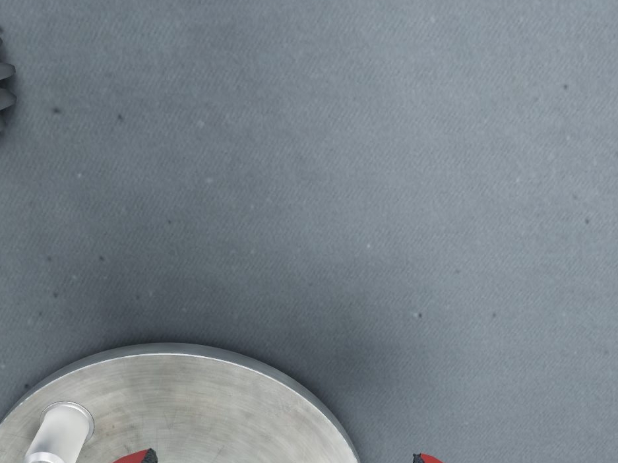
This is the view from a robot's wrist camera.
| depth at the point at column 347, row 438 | 23.8cm |
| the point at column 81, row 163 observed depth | 20.7cm |
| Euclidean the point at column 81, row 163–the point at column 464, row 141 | 11.4cm |
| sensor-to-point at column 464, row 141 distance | 21.0cm |
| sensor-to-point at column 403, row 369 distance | 23.5cm |
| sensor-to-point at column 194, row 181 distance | 21.0cm |
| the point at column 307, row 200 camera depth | 21.4cm |
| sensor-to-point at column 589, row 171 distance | 21.5cm |
